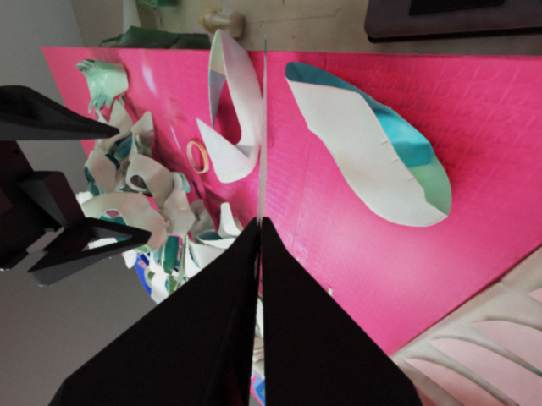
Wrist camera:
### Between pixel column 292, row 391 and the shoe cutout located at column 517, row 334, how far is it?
Close to 37.1 cm.

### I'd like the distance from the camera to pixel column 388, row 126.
Somewhere near 25.1 cm.

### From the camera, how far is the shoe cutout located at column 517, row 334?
It's about 23.8 cm away.

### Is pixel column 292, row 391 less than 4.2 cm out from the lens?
Yep

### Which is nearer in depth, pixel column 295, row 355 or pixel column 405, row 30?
It's pixel column 295, row 355.

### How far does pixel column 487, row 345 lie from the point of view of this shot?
26.9 cm, roughly.

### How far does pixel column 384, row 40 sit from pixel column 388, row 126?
Roughly 72.1 cm.

